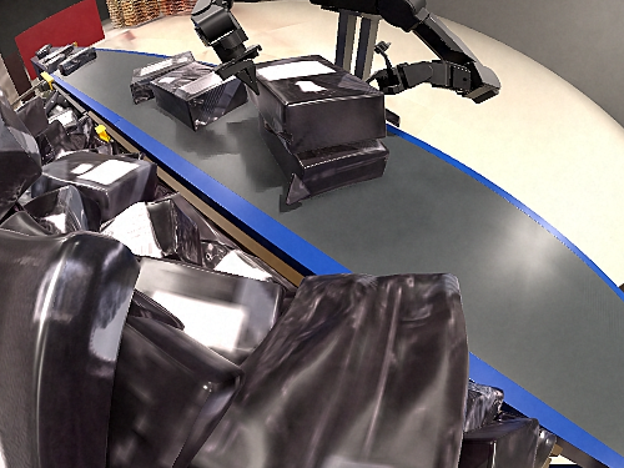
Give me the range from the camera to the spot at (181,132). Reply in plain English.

The camera is 79.4 cm from the spot at (181,132).

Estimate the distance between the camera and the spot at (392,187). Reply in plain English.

The depth is 68.6 cm.

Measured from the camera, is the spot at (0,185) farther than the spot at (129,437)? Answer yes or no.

Yes.

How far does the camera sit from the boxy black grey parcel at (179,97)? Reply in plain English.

I'd say 72.0 cm.

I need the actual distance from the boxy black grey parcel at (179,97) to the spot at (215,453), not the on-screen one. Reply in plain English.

About 88.2 cm, straight-line.

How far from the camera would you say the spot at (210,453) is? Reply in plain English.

Maybe 18.4 cm.

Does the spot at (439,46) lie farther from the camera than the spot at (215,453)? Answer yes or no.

Yes.

